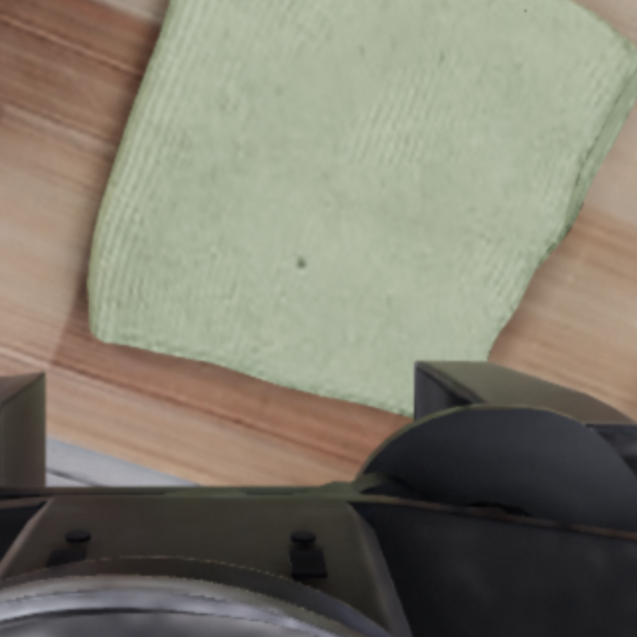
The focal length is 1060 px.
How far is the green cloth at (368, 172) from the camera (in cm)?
24.7
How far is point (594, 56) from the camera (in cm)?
23.3
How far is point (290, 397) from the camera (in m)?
0.27
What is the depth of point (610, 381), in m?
0.28
